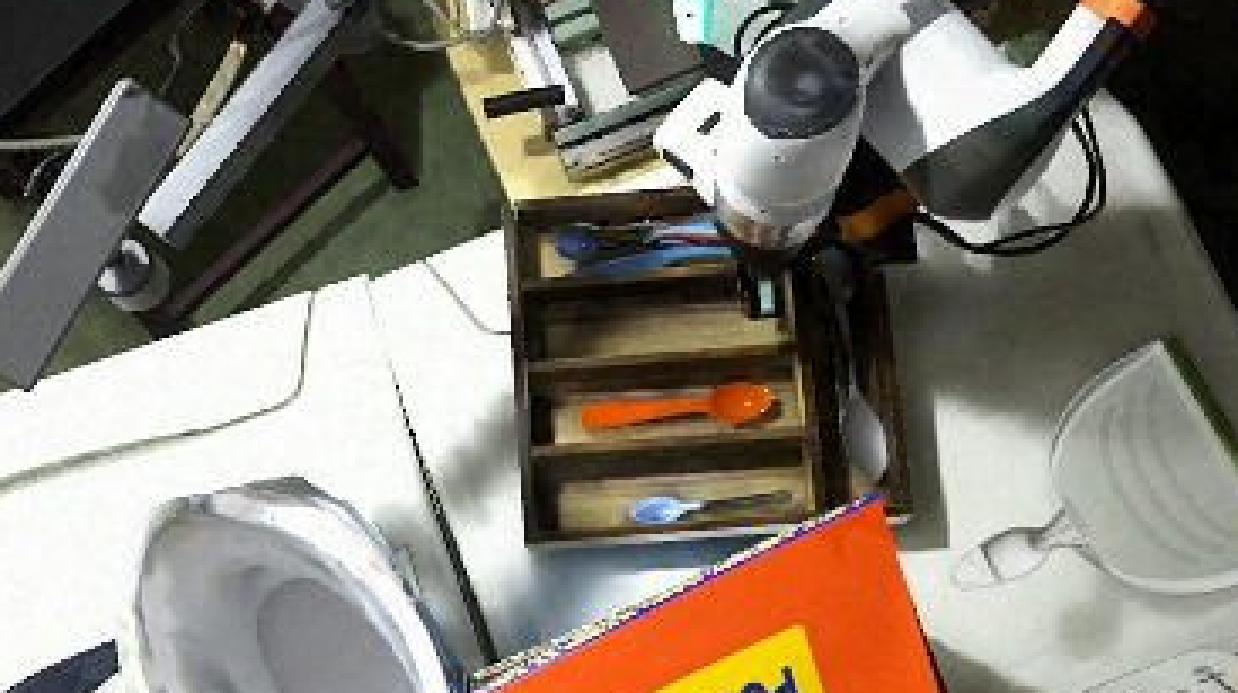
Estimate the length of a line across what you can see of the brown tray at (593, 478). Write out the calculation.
True span ≈ 31.0 cm
Edges: (514, 377), (892, 346)
Span in pixels = sqrt((892 - 514)^2 + (377 - 346)^2) = 379 px
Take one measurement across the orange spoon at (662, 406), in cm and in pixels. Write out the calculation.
True span ≈ 15.6 cm
Edges: (582, 412), (770, 400)
Span in pixels = sqrt((770 - 582)^2 + (412 - 400)^2) = 188 px
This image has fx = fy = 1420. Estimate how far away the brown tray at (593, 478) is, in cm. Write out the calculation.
Depth = focal length * true span / span in pixels = 1420 * 31.0 / 379 = 116.1 cm
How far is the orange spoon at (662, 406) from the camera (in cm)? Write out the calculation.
Depth = focal length * true span / span in pixels = 1420 * 15.6 / 188 = 117.8 cm
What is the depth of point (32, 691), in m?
1.16
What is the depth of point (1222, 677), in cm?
106.3
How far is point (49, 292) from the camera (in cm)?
76.2
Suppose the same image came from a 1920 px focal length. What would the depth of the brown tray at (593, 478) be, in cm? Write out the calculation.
Depth = focal length * true span / span in pixels = 1920 * 31.0 / 379 = 157.0 cm
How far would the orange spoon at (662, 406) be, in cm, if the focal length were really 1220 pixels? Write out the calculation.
Depth = focal length * true span / span in pixels = 1220 * 15.6 / 188 = 101.2 cm
